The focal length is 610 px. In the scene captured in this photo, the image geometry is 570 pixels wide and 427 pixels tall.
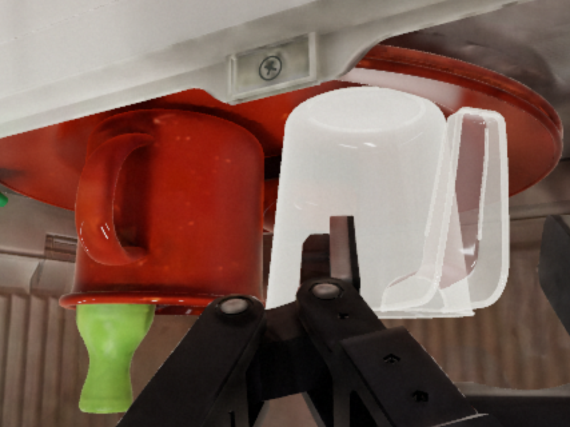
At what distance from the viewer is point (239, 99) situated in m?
0.131

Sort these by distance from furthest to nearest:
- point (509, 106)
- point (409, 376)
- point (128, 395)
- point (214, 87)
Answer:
point (128, 395), point (509, 106), point (214, 87), point (409, 376)

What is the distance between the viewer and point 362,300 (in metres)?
0.119

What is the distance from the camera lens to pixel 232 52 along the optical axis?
0.441 ft

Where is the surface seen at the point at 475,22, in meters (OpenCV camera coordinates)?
(0.062, -0.062, 0.196)

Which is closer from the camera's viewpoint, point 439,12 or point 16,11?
point 439,12

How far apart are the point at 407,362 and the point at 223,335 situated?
0.034 meters

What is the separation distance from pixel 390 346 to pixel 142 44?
85 millimetres

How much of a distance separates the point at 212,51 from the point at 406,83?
0.076 metres

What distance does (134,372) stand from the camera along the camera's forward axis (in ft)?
1.297

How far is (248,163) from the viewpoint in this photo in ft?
0.858

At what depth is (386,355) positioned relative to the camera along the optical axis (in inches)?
3.78

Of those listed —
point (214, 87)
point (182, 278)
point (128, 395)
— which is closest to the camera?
point (214, 87)

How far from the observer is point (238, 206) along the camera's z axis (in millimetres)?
252

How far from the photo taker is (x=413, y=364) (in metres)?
0.093

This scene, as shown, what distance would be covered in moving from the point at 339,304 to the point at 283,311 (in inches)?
0.58

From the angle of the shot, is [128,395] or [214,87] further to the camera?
[128,395]

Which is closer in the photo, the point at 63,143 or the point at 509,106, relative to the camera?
the point at 509,106

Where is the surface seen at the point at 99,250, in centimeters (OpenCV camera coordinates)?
(-6.3, 1.3, 21.2)

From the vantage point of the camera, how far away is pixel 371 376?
91 mm

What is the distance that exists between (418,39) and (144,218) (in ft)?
0.396

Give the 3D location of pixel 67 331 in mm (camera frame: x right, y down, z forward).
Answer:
(-124, 68, 355)

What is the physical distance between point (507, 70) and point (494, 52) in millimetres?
18
